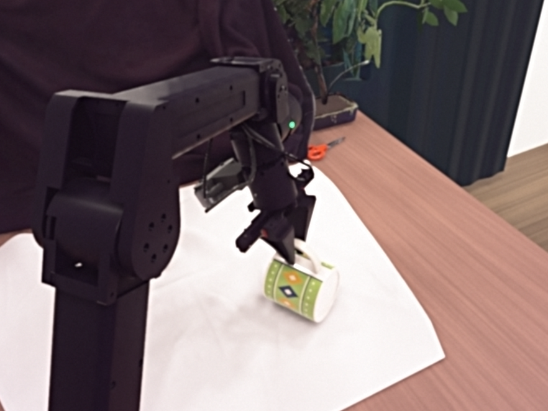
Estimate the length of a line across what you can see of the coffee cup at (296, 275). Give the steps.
Physical size ≈ 11.1 cm
Opposite edges: (269, 261), (336, 295)
Size in the image = √((336 - 269)² + (295 - 261)²) = 75 px
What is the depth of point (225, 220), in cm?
82.3
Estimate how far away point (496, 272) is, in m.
0.669
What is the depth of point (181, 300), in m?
0.668
